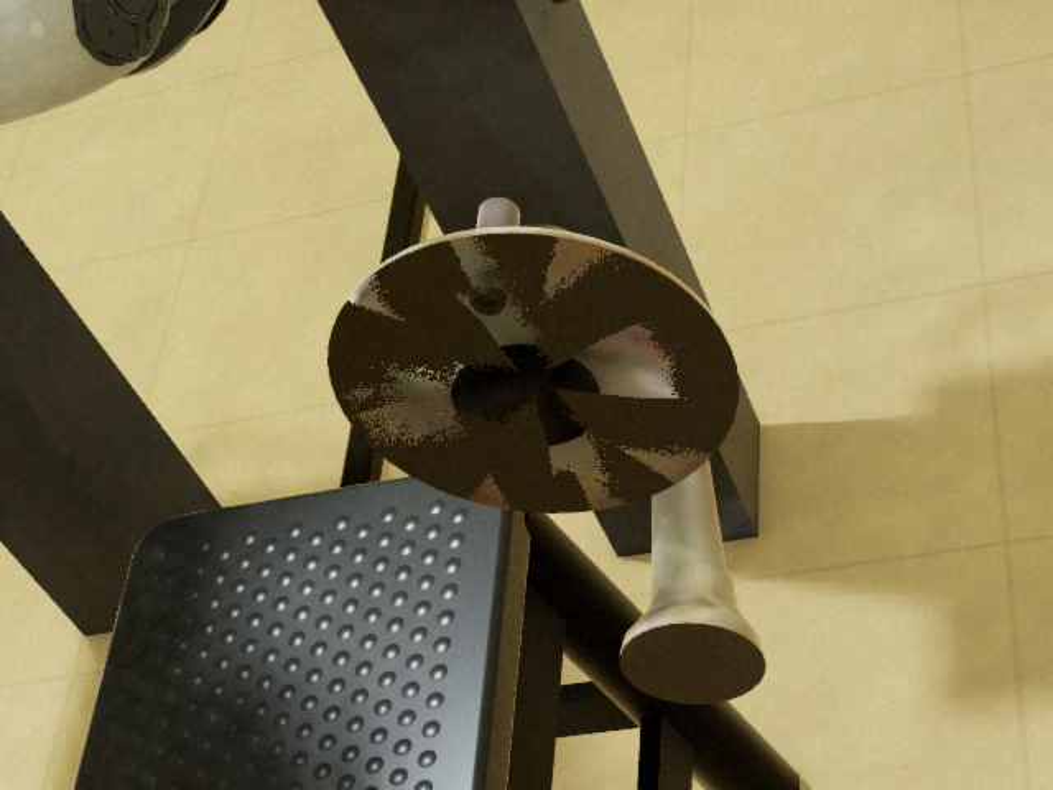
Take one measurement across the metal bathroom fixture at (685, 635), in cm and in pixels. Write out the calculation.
True size ≈ 8.5 cm
Opposite edges: (651, 519), (705, 704)
Size in the image = √((705 − 651)² + (704 − 519)²) = 193 px
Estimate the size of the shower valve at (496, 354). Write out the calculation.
True size ≈ 14.8 cm
Opposite edges: (350, 293), (718, 447)
Size in the image = √((718 − 350)² + (447 − 293)²) = 399 px
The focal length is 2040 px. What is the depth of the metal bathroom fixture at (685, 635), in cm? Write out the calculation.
Distance = focal length × true size / size in the image = 2040 × 8.5 / 193 = 89.8 cm
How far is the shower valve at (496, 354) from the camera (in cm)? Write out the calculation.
Distance = focal length × true size / size in the image = 2040 × 14.8 / 399 = 75.7 cm
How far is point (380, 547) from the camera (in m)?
1.319
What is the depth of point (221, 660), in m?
1.303
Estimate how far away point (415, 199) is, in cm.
227.5
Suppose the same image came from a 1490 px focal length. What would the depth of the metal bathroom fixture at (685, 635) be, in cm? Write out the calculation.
Distance = focal length × true size / size in the image = 1490 × 8.5 / 193 = 65.6 cm
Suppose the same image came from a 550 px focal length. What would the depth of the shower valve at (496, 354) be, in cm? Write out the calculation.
Distance = focal length × true size / size in the image = 550 × 14.8 / 399 = 20.4 cm
